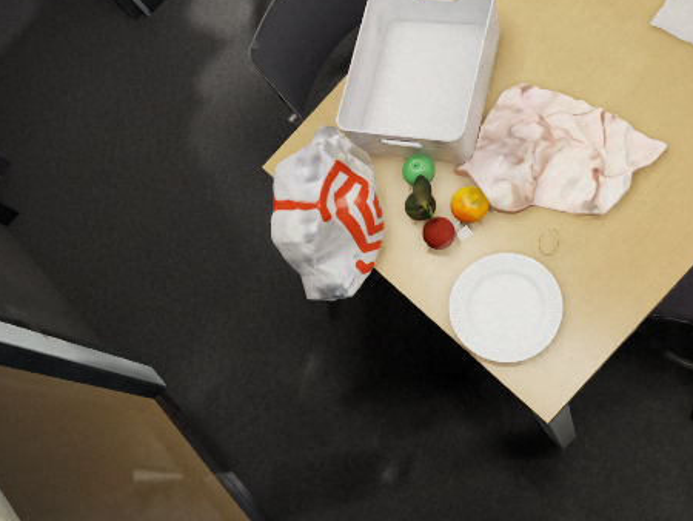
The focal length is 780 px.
camera-to-chair @ <334, 3> distance: 6.4 ft
the white plastic bin @ <410, 60> depth (from camera): 6.2 ft
nearer of the white plate @ <515, 298> and the surface at <447, 423>: the white plate @ <515, 298>
